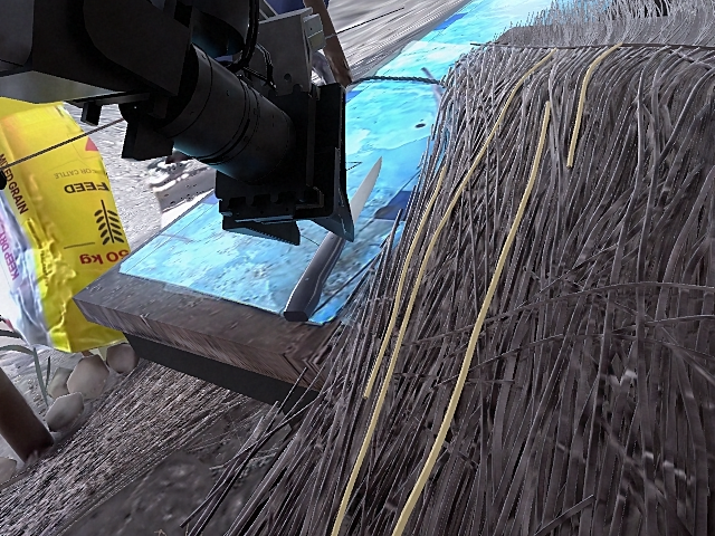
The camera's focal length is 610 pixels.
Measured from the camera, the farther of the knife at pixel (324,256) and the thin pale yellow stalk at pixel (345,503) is the knife.
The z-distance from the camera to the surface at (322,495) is thirty-two centimetres.
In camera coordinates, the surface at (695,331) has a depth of thirty centimetres.
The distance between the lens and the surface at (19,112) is one hundred thirty-three centimetres.
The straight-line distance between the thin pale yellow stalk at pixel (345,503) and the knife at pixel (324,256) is twenty-three centimetres.
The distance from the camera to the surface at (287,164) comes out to forty-one centimetres.
